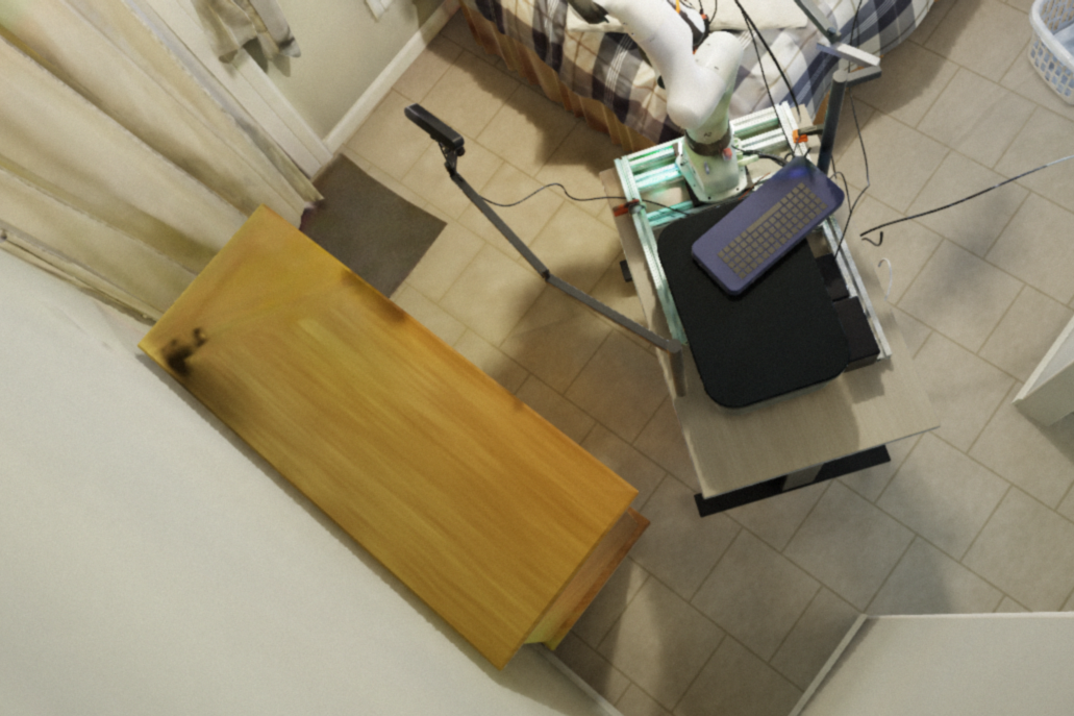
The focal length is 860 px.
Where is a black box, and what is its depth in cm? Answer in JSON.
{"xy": [732, 349], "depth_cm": 207.5}
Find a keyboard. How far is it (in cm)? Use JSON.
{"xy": [806, 200], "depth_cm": 212.6}
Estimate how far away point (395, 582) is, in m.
2.222
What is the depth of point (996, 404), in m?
2.831
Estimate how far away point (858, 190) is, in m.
3.109
